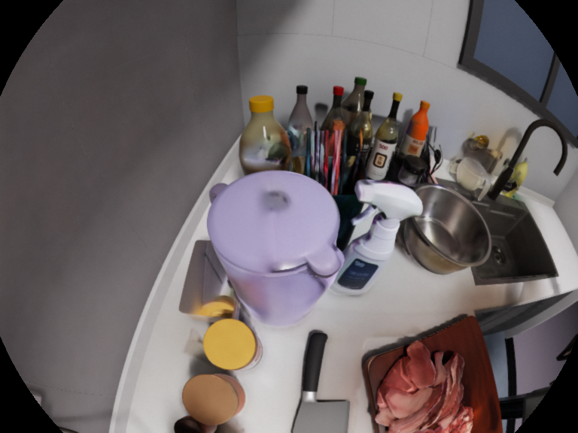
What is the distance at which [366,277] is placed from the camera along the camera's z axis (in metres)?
0.34

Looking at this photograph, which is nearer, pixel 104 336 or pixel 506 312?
pixel 104 336

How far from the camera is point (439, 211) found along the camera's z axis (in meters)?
0.52

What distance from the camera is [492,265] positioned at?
64.4 cm

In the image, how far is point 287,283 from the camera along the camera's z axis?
0.20 meters

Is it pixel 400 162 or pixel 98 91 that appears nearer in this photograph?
pixel 98 91

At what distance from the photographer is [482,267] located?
643mm

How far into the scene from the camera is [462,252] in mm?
452

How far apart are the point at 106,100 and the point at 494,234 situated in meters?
1.43

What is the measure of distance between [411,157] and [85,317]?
2.766ft

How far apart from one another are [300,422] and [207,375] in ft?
0.57

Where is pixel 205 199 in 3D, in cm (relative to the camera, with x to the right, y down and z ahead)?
(-22.2, -4.5, 53.9)

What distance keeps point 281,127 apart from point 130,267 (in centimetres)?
35.7

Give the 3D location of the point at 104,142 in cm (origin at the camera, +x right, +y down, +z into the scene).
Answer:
(-25.6, -10.3, 21.0)

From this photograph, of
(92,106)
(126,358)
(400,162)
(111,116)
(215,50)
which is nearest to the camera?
(92,106)

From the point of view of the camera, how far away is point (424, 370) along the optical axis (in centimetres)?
24.4

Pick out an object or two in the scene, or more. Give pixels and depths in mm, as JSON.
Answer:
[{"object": "stainless steel container", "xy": [445, 241], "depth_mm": 488}, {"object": "grey sink", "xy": [527, 245], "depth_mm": 568}, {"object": "raw meat slice", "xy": [401, 423], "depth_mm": 195}, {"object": "labelled bottle", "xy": [382, 134], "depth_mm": 496}]

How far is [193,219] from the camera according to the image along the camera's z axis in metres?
0.49
